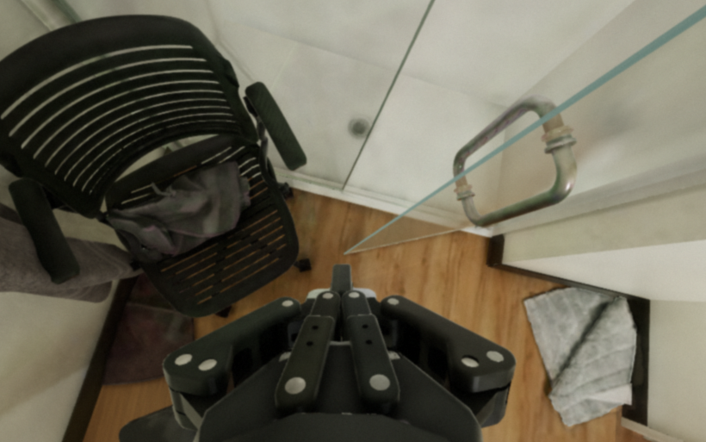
**What depth would a depth sensor at the camera report for the glass shower door at (590,140)? Report lengths in metres. Just the number.**
0.395

**Tell me the distance between the camera and the dark grey cloth at (173,221). Report lengths in metres. Just the number.**
0.875

**Compute the norm of the vector from the dark grey cloth at (173,221) to the spot at pixel (139,357). Report lengths in metres. Just the number.**
0.676

**Does the camera see the spot at pixel (443,384) at a greater distance than the bath mat at (584,374)?**
no

**Need the farther of the spot at pixel (75,294) and the spot at pixel (139,357) from the camera.**
spot at pixel (139,357)

**If I'm looking through this camera, how far away is the spot at pixel (699,284)? Report lengths in metres. Just the number.**
1.114

**how far away is the spot at pixel (93,292) from the camera in this shot
Report lengths in metres. Just the number.**
0.804

**please estimate depth for the spot at pixel (555,375)
Report lengths in metres. Just the number.**
1.489

